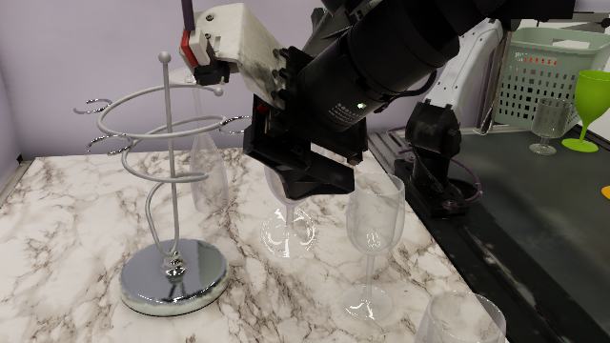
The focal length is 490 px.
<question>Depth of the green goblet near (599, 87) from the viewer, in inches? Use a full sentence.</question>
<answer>From the lens, the green goblet near (599, 87) is about 41.4 inches away.</answer>
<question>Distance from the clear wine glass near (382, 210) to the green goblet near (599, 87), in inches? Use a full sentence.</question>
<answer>In the real scene, the green goblet near (599, 87) and the clear wine glass near (382, 210) are separated by 30.1 inches, point to point.</answer>
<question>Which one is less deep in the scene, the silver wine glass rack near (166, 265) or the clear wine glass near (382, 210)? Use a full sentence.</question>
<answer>Comparing how far the silver wine glass rack near (166, 265) and the clear wine glass near (382, 210) are from the camera, the nearer is the clear wine glass.</answer>
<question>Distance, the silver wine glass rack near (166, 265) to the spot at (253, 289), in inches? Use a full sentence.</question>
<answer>The 3D distance between the silver wine glass rack near (166, 265) and the spot at (253, 289) comes to 4.8 inches.</answer>
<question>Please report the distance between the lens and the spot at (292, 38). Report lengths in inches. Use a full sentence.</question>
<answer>The estimated depth of the spot at (292, 38) from the camera is 41.9 inches.</answer>
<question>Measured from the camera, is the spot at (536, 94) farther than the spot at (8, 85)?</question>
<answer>yes</answer>
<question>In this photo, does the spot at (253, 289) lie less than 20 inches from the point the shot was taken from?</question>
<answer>no</answer>
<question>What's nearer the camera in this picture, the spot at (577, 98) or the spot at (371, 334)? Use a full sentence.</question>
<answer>Looking at the spot at (577, 98) and the spot at (371, 334), what sits nearer the lens is the spot at (371, 334).</answer>
